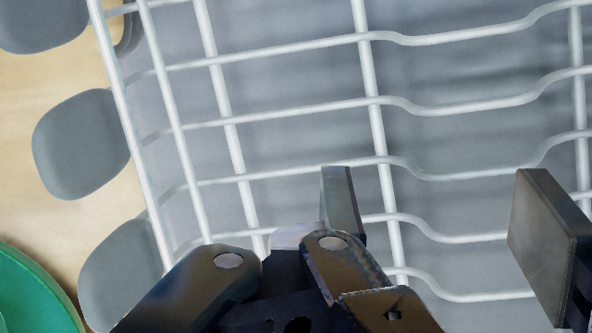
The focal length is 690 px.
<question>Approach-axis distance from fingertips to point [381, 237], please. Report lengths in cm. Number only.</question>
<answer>17.5</answer>
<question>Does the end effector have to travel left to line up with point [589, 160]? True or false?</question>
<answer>False.</answer>
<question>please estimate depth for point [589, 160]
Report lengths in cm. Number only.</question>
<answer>33.3</answer>
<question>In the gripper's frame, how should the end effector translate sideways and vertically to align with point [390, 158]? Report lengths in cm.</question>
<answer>right by 1.3, down by 4.9</answer>
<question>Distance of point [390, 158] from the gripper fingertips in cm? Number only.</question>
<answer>15.5</answer>
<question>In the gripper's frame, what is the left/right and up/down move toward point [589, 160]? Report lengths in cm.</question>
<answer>right by 11.1, down by 5.3</answer>
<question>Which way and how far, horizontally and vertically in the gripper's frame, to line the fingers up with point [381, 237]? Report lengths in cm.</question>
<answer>right by 1.5, down by 10.7</answer>
